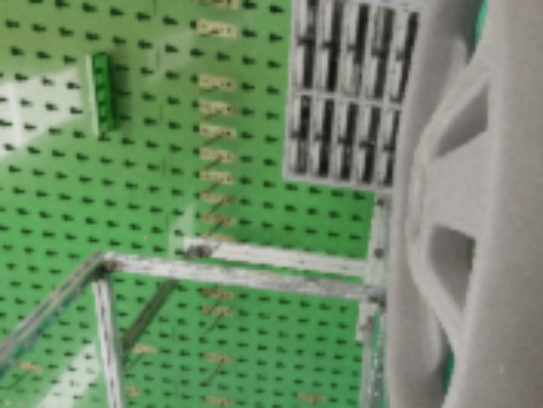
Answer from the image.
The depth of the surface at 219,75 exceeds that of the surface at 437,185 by 0.93 m.
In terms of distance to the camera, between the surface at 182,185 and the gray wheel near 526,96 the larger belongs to the surface at 182,185.
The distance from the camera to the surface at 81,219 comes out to 1.39 m.
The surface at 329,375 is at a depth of 1.43 m.
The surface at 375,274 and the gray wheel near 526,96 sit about 1.12 m from each other.
